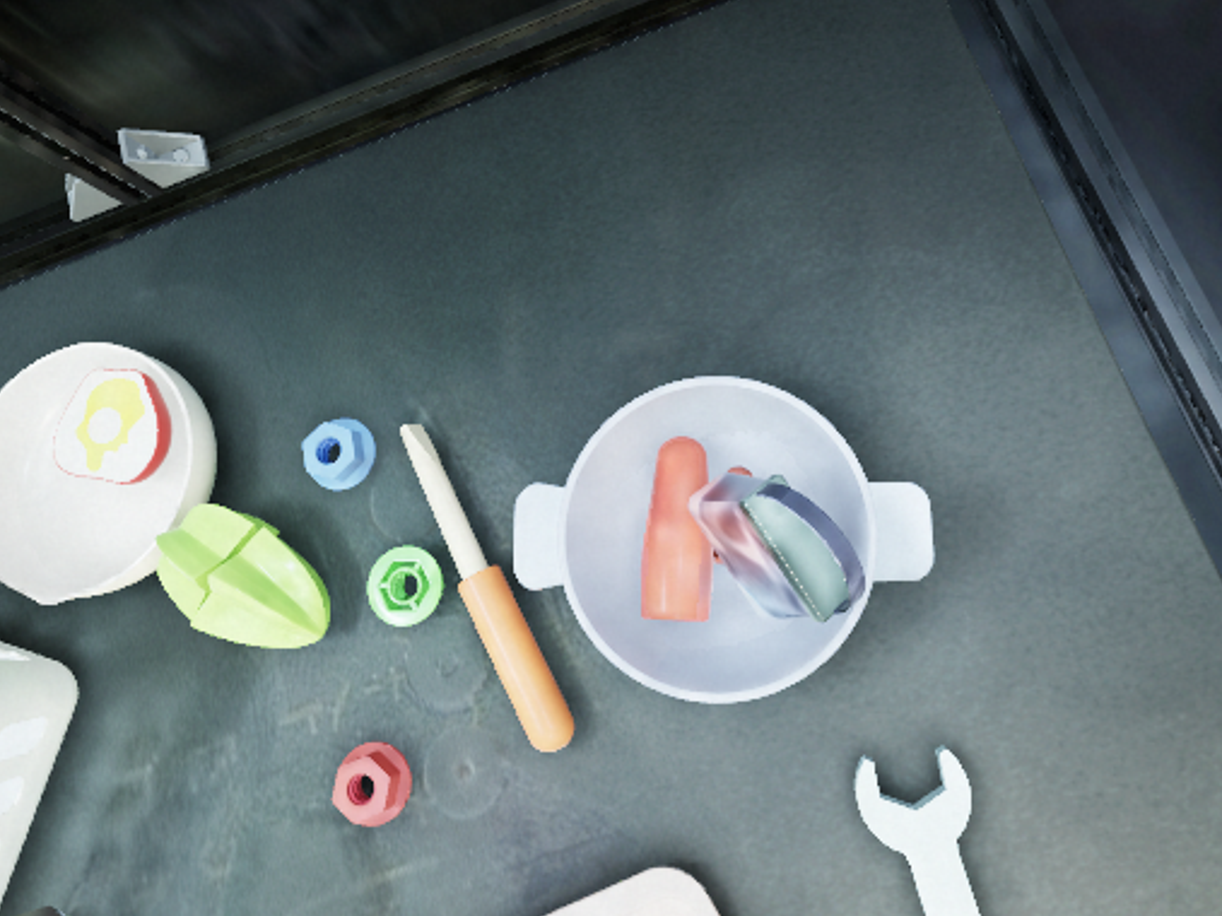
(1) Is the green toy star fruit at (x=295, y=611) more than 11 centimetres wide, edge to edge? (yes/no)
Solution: No
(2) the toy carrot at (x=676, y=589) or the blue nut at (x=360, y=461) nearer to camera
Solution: The toy carrot.
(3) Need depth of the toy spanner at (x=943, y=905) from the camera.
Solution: 32 centimetres from the camera.
